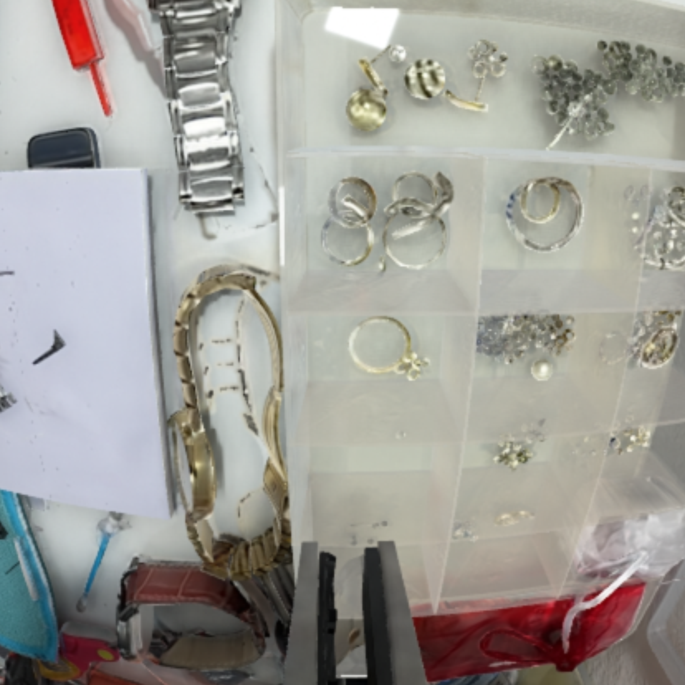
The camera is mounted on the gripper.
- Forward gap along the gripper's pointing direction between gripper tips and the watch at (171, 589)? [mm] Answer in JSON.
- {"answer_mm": 42}
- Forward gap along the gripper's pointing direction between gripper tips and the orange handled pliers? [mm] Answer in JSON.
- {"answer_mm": 46}
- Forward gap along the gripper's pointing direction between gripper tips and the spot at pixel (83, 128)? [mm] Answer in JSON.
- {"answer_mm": 57}
